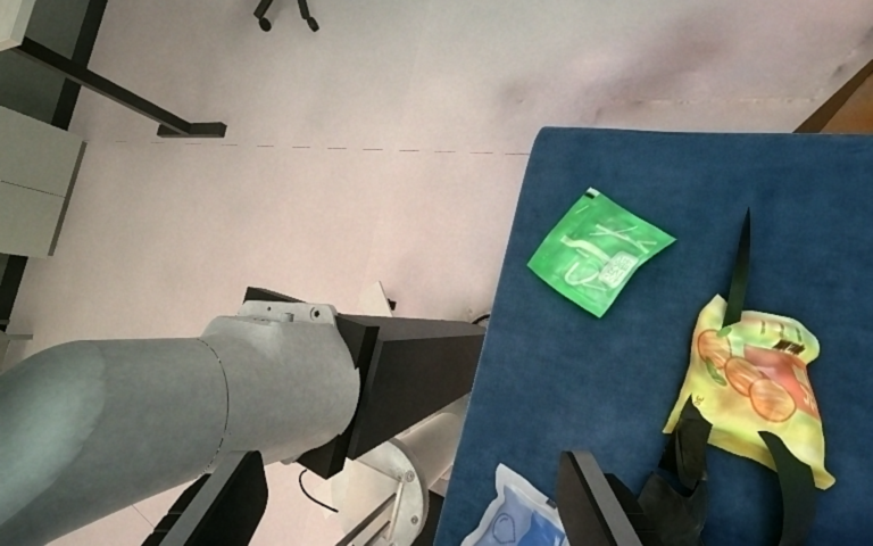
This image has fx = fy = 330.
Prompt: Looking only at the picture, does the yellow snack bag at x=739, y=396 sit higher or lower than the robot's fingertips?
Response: In the picture, the yellow snack bag at x=739, y=396 appears higher than the robot's fingertips.

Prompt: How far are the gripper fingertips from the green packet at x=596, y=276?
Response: roughly 25.2 centimeters

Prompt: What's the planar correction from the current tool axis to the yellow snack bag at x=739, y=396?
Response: You'd move 22.2 centimeters right and 6.8 centimeters down.

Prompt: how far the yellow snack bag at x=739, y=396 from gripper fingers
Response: That's about 26.0 centimeters.

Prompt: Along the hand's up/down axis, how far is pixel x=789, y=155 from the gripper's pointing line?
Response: Around 9.7 centimeters up, I think.

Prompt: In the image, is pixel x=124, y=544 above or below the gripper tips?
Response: In the image, pixel x=124, y=544 is below the gripper tips.

